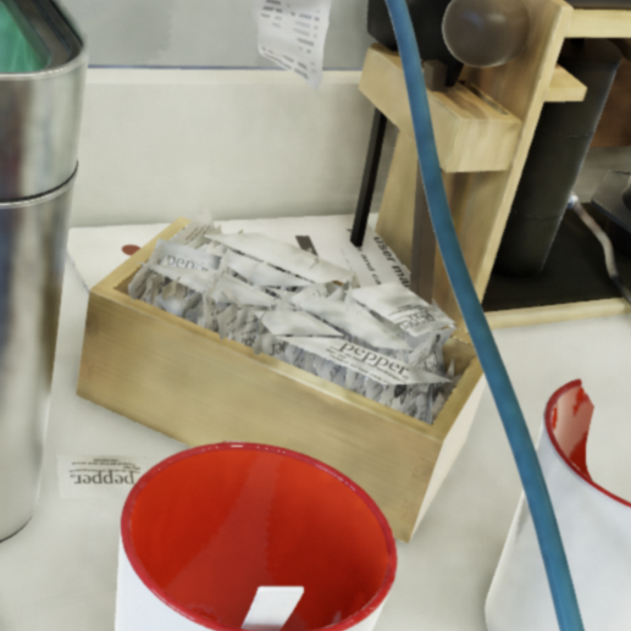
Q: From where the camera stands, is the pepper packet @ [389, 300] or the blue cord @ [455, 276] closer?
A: The blue cord.
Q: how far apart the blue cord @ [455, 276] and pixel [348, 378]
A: 3.4 inches.
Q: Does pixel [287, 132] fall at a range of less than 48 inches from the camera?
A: Yes.
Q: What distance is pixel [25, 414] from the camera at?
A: 20.0 inches.
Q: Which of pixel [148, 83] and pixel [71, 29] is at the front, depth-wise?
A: Pixel [71, 29].
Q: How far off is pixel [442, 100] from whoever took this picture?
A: 26.5 inches.
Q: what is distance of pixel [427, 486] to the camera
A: 22.5 inches.
